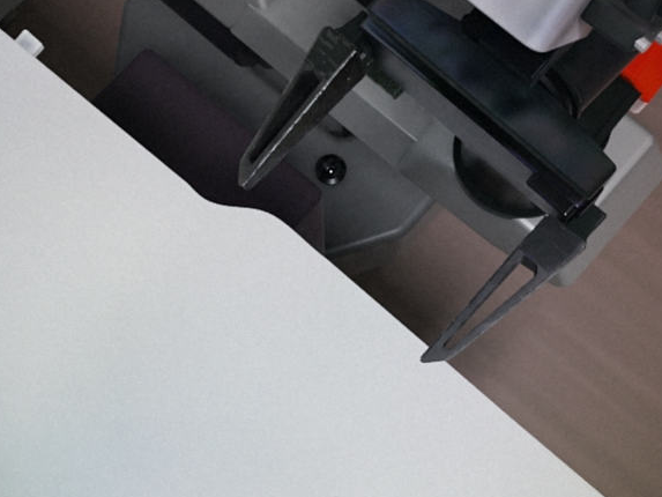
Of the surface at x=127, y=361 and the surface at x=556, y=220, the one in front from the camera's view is the surface at x=556, y=220.
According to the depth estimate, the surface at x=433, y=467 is 50.9 centimeters from the camera.
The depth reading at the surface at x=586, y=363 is 127.4 centimeters.
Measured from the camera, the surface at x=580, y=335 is 128.4 centimeters away.
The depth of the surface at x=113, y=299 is 53.4 centimeters.
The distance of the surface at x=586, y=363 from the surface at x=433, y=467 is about 83.9 centimeters.
